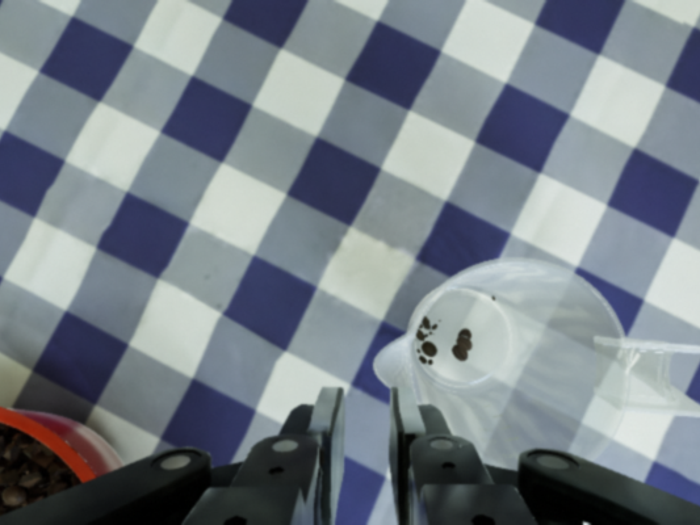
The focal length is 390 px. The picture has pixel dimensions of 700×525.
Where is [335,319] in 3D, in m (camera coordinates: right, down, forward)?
(-0.008, 0.034, 0.229)

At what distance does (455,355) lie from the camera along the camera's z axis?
0.709 feet

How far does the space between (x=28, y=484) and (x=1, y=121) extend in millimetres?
212

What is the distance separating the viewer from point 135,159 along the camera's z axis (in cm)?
24.3

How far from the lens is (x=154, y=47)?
0.805ft

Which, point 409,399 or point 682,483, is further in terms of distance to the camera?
point 682,483

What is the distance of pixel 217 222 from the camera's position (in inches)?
9.34

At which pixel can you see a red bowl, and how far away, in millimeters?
(92, 461), 191 millimeters

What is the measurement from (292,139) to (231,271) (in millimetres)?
88

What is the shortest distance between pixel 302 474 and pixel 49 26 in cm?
31.7

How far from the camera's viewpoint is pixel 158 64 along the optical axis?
245 mm

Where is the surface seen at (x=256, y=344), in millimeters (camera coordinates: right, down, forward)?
(-55, 49, 232)

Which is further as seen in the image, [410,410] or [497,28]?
[497,28]

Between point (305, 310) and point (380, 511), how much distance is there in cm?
12.4

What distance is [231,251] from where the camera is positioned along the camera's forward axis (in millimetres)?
236

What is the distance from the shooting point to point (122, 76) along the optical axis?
0.806 ft

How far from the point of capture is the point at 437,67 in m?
0.233

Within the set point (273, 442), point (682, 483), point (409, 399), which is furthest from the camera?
point (682, 483)
